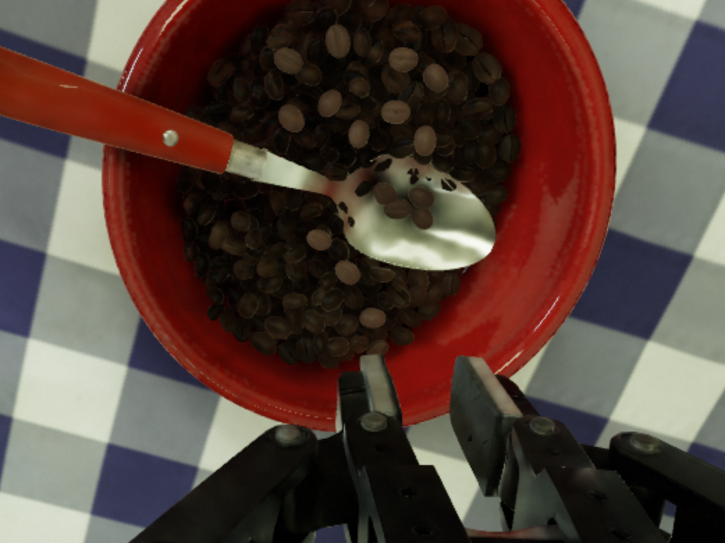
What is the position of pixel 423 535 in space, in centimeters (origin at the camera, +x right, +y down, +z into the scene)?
(0.9, 3.9, 8.6)

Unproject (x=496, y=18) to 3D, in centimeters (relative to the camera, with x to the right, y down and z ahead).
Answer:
(4.1, -7.9, 20.0)

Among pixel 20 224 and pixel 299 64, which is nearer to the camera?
pixel 299 64

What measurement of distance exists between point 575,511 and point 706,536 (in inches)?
1.28

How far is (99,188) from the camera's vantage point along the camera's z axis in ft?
0.77

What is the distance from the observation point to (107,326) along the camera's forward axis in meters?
0.25

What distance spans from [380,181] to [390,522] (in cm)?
16.1

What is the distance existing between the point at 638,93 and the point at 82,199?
225 millimetres

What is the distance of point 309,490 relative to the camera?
0.11 metres

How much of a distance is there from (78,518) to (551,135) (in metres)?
0.27

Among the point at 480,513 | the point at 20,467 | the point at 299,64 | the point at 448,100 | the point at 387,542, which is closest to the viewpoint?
the point at 387,542

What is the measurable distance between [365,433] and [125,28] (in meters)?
0.18

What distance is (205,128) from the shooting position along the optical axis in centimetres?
18.3

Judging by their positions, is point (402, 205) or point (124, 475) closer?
point (402, 205)

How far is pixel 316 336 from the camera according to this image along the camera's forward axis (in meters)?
0.22

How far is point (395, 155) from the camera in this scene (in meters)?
0.22

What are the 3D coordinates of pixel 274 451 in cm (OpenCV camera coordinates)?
(-1.7, 3.5, 11.1)

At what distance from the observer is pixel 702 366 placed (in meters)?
0.28

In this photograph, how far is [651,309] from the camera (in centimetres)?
27.4

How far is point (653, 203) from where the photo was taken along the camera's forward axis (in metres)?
0.26

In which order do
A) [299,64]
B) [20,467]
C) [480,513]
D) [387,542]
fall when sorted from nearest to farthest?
[387,542] → [299,64] → [20,467] → [480,513]

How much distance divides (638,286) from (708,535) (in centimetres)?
17.6

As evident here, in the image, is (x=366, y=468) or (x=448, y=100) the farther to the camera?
(x=448, y=100)
